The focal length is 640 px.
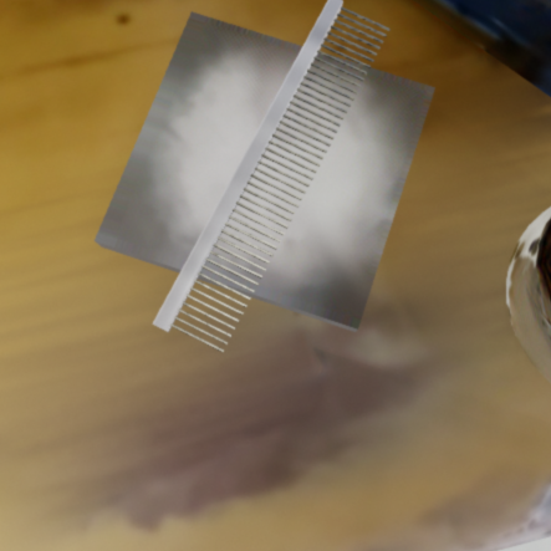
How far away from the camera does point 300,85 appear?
25.6 centimetres

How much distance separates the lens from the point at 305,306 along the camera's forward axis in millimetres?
240

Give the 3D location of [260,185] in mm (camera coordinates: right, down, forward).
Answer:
(-6, -35, 250)

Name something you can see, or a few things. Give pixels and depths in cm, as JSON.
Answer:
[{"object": "silver metal comb", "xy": [177, 295], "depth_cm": 23.5}]

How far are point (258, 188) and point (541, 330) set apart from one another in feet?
0.381

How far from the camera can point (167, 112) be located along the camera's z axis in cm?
25.6

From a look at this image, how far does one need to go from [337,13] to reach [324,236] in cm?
9.3

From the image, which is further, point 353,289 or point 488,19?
point 488,19

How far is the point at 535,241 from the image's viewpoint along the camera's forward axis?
230mm

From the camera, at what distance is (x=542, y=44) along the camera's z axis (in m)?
0.254

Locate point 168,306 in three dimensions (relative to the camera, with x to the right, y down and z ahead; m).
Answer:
(-0.039, 0.011, 0.234)

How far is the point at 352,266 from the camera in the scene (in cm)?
24.3

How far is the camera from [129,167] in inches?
9.92

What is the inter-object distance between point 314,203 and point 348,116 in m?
0.039

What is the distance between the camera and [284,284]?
24.2 centimetres
